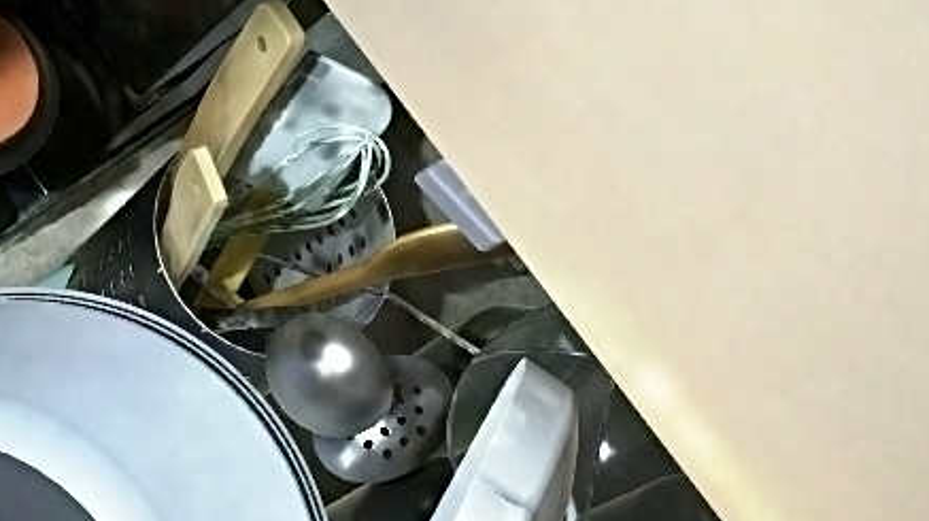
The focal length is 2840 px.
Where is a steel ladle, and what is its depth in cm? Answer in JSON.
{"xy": [341, 390], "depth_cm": 122.4}
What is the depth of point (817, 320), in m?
0.75
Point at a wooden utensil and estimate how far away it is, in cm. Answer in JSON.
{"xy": [194, 224], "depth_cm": 117.7}
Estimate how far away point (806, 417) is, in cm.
78.4
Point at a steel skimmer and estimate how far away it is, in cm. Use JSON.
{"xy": [436, 402], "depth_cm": 126.1}
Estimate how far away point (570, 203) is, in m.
0.81
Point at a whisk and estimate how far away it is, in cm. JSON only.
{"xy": [370, 137], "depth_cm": 126.7}
